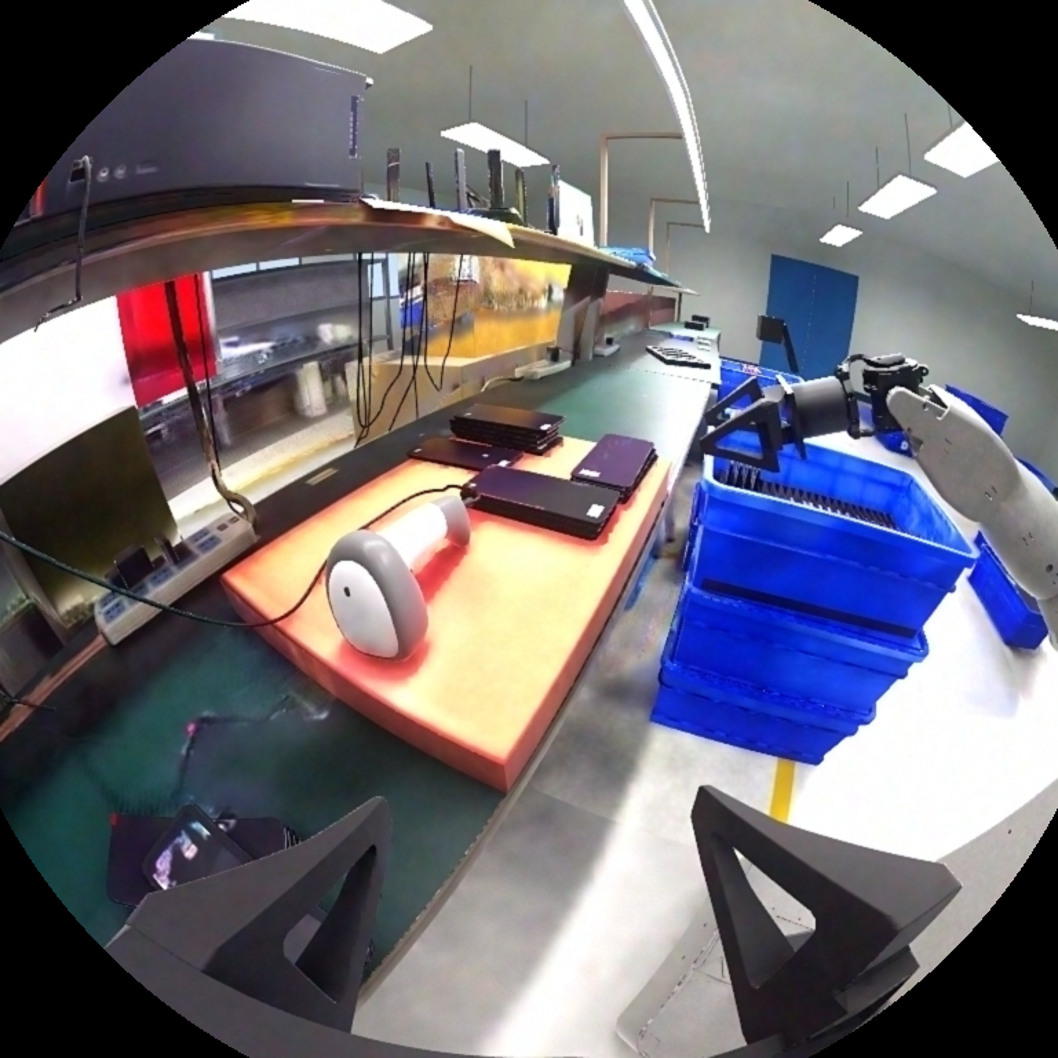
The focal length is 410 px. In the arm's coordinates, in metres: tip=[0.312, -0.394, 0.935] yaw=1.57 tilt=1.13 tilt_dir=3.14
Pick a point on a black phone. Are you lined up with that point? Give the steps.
Black phone: pixel (513, 491)
Going straight down, the gripper lands at: (530, 923)
Error right in the image ~ -0.020 m
Error up in the image ~ 0.363 m
Image right, in the arm's axes = (cos(yaw), sin(yaw)) = (cos(1.57), sin(1.57)) = (0.001, 1.000)
Image up, in the arm's axes = (-sin(yaw), cos(yaw)) = (-1.000, 0.001)
Move = error right * image right + error up * image up = -0.020 * (0.001, 1.000) + 0.363 * (-1.000, 0.001) = (-0.363, -0.020) m
New position = tip + move = (0.312, -0.394) + (-0.363, -0.020) = (-0.051, -0.414) m
Distance to move = sqrt((-0.363)**2 + (-0.020)**2) = 0.364 m
Lined up (within 0.02 m)? 0.364 >= 0.02, so no
